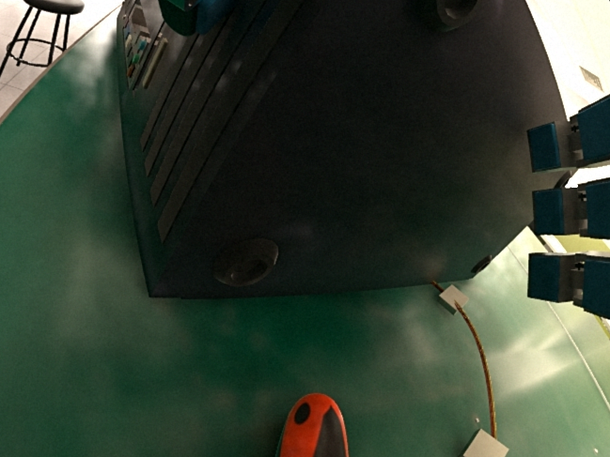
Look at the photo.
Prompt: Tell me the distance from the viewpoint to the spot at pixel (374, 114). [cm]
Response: Around 11.4 cm.

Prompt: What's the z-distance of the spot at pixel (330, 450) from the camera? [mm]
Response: Around 103 mm.

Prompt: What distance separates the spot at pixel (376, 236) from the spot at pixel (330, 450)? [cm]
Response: Around 11.1 cm.

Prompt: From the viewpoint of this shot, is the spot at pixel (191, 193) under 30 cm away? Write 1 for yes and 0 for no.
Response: 1

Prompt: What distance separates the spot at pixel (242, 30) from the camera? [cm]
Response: Around 10.1 cm.

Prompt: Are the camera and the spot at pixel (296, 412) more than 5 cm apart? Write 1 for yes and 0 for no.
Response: 1

